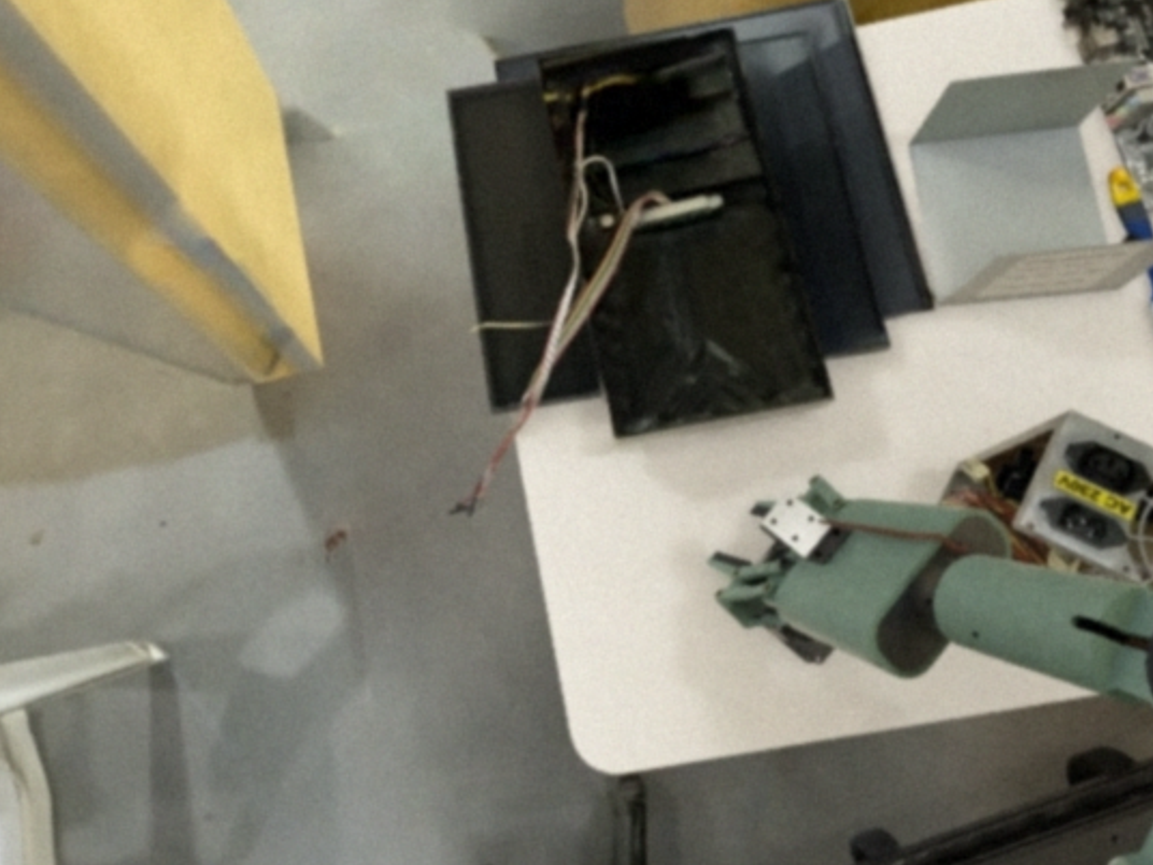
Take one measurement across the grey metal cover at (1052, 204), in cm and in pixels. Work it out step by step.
Actual size: about 17.4 cm
Opposite edges: (1036, 71), (1063, 294)
Size in the image = sqrt((1063 - 1036)^2 + (294 - 71)^2) = 225 px
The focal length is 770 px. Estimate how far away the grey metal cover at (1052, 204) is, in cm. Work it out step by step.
Distance = focal length * actual size / size in the image = 770 * 17.4 / 225 = 59.5 cm
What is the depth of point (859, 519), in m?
0.467
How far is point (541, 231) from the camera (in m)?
0.678
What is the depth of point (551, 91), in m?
0.679
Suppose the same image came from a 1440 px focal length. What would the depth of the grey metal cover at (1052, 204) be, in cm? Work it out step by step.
Distance = focal length * actual size / size in the image = 1440 * 17.4 / 225 = 111.4 cm
